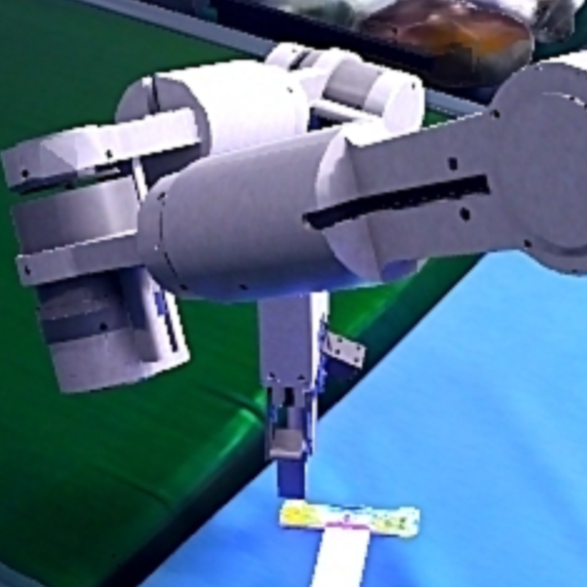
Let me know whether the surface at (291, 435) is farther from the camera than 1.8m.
No.

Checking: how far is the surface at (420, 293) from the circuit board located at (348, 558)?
It comes to 0.43m.

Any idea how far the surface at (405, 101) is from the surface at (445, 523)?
0.43m or so.

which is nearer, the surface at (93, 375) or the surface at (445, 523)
Pretty sure it's the surface at (93, 375).

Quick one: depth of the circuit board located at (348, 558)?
Looks like 1.41m.

